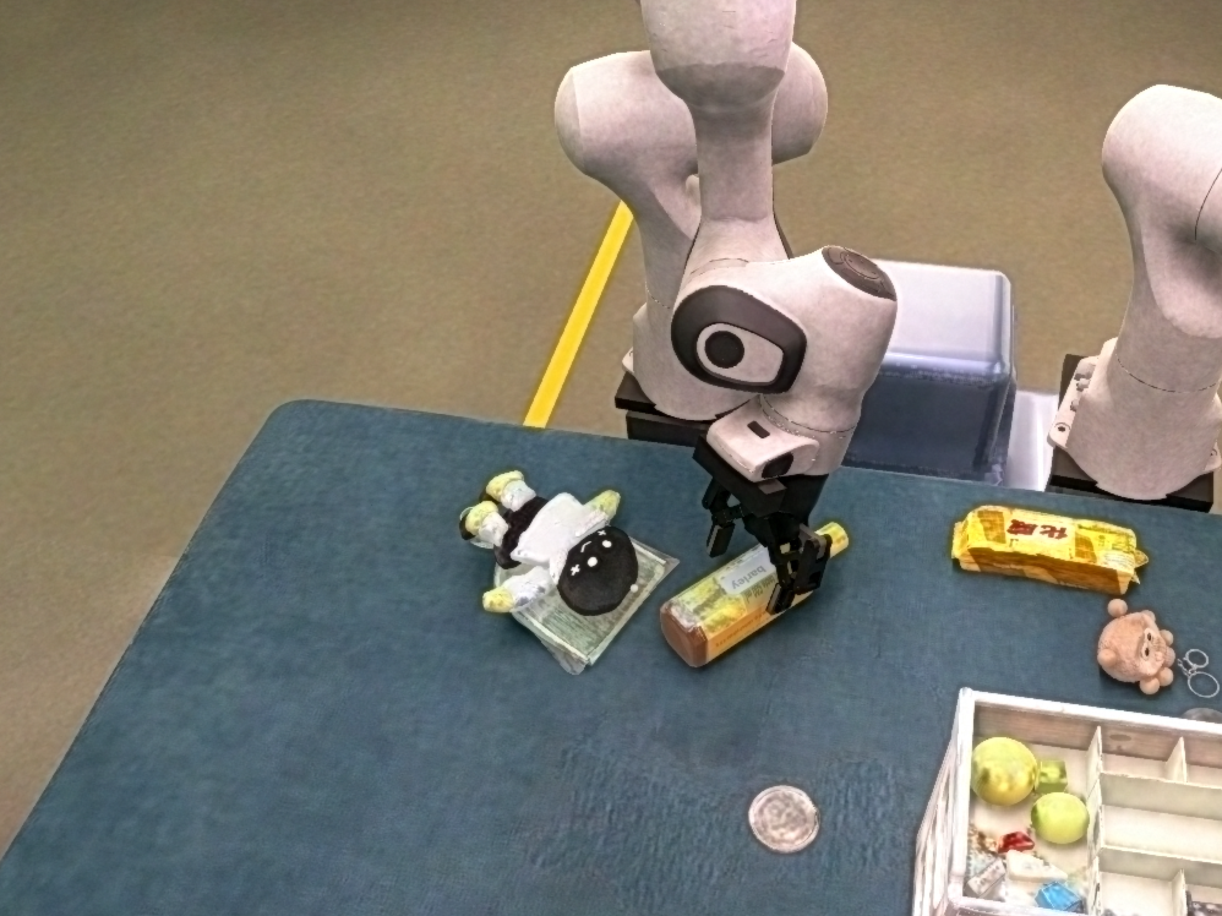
* **the yellow snack package maximum length:** 19.3 cm
* **the yellow snack package width estimate:** 6.8 cm
* **the larger yellow-green ball at pixel 1013,774 range from camera:** 78.5 cm
* **range the teddy bear keychain at pixel 1138,655 to the larger yellow-green ball at pixel 1013,774:** 35.0 cm
